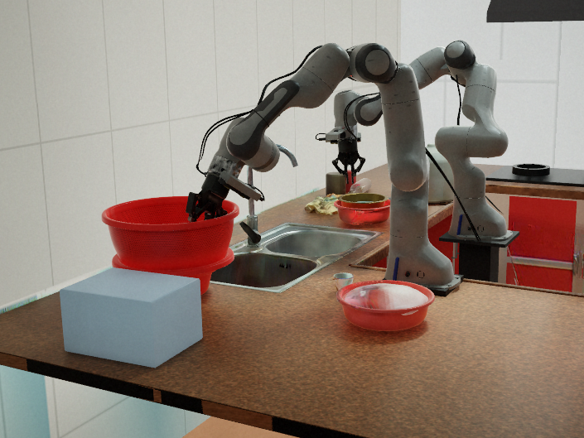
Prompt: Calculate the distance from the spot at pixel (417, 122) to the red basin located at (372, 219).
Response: approx 0.89 metres

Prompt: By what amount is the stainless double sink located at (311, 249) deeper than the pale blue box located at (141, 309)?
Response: 1.33 metres more distance.

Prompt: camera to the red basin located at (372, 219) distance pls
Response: 3.17 metres.

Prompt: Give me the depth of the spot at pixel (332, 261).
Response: 2.71 metres from the camera.

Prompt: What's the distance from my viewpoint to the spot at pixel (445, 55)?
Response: Close to 2.99 metres.

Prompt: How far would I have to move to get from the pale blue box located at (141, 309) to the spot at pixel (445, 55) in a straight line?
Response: About 1.64 metres.

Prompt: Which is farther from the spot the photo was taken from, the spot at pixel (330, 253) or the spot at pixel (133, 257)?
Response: The spot at pixel (330, 253) lies farther out.

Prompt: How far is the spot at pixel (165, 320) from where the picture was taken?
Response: Its depth is about 1.90 metres.

